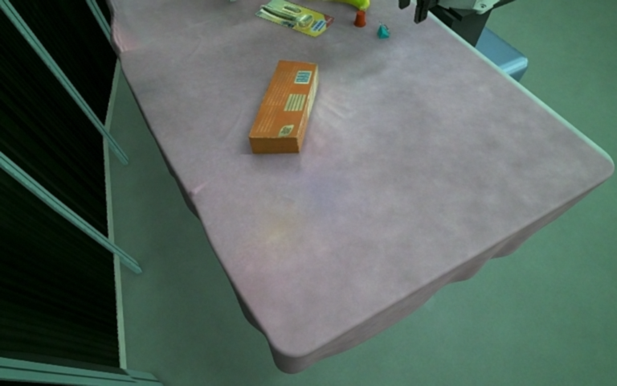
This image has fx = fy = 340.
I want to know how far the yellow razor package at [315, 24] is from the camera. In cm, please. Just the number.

85.8

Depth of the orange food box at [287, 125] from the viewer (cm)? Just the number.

61.7

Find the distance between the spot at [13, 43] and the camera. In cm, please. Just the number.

94.4

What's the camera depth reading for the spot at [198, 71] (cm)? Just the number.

77.3

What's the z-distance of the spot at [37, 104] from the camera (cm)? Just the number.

96.9

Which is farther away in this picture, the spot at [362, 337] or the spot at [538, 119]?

spot at [538, 119]

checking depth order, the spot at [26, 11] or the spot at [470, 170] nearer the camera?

spot at [470, 170]

